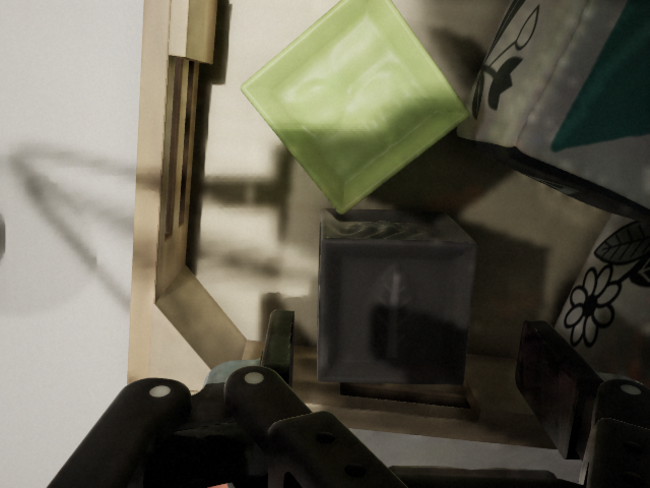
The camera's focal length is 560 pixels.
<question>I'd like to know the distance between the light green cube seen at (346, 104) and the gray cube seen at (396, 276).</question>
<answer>They're about 61 millimeters apart.</answer>
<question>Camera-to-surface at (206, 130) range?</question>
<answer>It's about 233 millimeters away.</answer>
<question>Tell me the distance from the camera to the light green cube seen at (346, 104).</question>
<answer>It's about 183 millimeters away.</answer>
